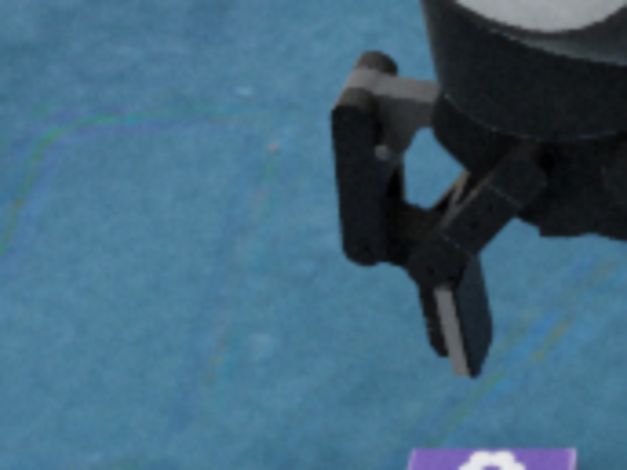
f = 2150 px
- At what distance from the camera does point <410, 227> appear?
- around 24.1 inches
- Which is closest to the camera between point <588, 45> and point <603, 198>?
- point <588, 45>
- Please estimate how far point <588, 45> lies from point <475, 103>.
- around 6.8 inches
- Distance between point <497, 1> and point <457, 271> please
- around 10.3 inches
- Say which is nearer to the lens: point <497, 1> or point <475, 103>.
- point <497, 1>
- How far does point <606, 52> lie from the point of view of this shot?
- around 14.3 inches
